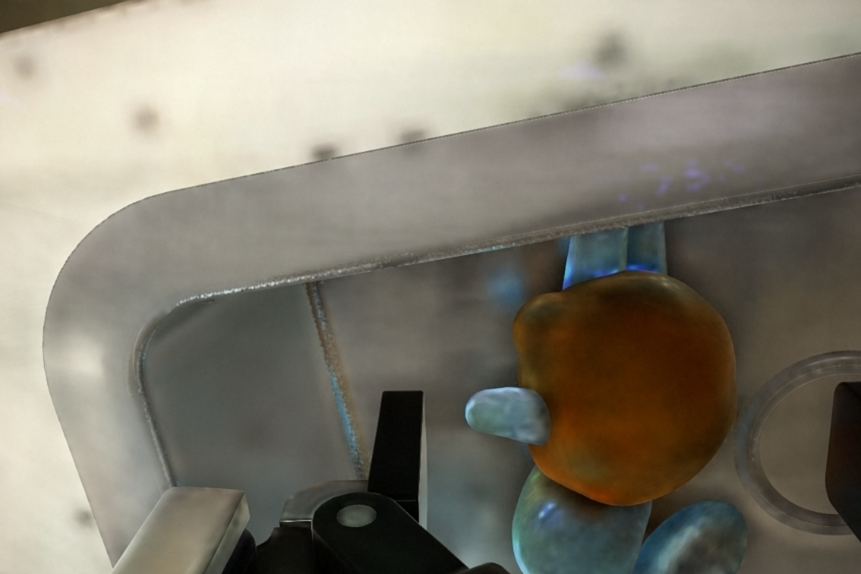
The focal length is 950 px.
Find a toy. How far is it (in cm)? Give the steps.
Position in the image: (638, 343)
Edges: (473, 428), (739, 410)
Size in pixels = √((739 - 473)² + (428 - 410)²) = 267 px
Real size ≈ 4.9 cm
Depth = focal length · real size / size in pixels = 950 · 4.9 / 267 = 17.4 cm
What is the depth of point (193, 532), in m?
0.105
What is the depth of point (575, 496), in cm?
18.2
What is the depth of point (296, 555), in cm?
11.8
